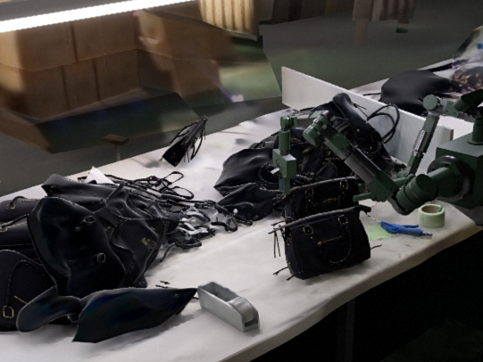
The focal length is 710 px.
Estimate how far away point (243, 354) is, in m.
2.24
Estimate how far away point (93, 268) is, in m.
2.48
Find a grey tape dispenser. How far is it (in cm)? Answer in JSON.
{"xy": [207, 292], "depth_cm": 238.3}
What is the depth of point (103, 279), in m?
2.50
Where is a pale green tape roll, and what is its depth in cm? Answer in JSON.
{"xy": [429, 210], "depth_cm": 300.6}
